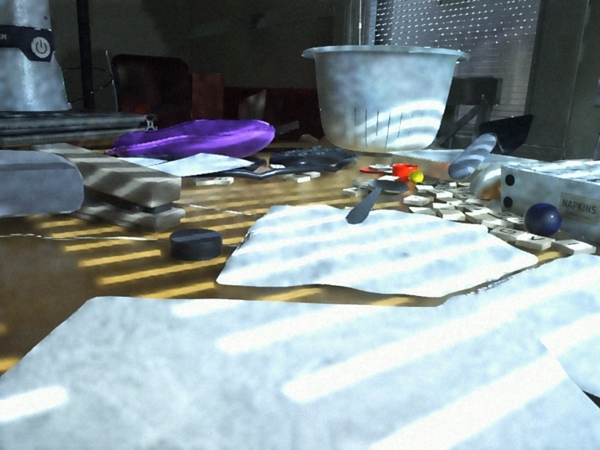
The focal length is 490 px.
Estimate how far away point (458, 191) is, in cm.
49.0
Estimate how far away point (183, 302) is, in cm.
18.1
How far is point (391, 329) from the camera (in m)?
0.17
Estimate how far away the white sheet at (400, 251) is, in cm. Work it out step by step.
True span ≈ 17.5 cm
Edges: (241, 242), (537, 260)
Span in the image = √((537 − 241)² + (260 − 242)²) = 297 px
Distance from the camera = focal length × true span ÷ span in the image = 490 × 17.5 ÷ 297 = 28.9 cm
